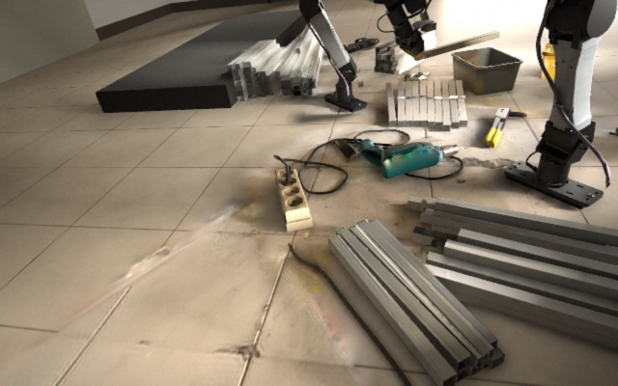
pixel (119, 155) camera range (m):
1.4
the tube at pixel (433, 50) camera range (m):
1.4
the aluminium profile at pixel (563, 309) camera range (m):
0.6
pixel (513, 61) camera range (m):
1.4
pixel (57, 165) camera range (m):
1.3
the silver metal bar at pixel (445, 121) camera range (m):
1.2
